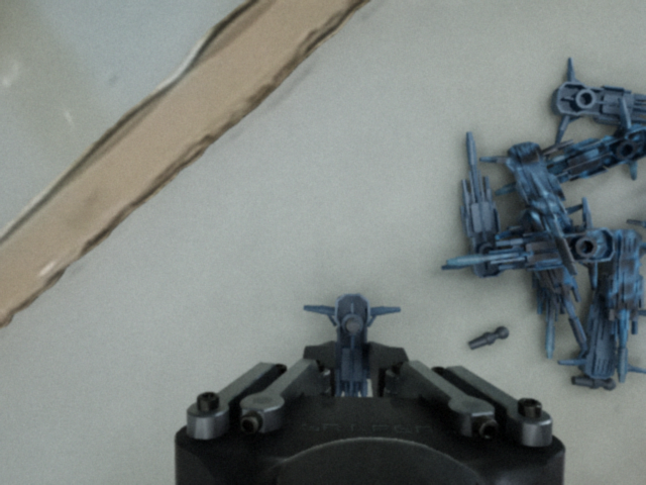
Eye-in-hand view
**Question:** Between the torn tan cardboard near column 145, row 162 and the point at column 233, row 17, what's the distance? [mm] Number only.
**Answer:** 93

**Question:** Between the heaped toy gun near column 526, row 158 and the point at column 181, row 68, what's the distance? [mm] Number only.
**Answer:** 192

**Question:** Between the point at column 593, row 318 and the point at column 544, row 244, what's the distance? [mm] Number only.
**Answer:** 60

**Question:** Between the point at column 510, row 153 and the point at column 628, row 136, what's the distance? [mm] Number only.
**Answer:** 59

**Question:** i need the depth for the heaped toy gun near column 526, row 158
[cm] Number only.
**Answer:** 24.4

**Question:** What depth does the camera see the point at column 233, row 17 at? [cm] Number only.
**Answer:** 26.0

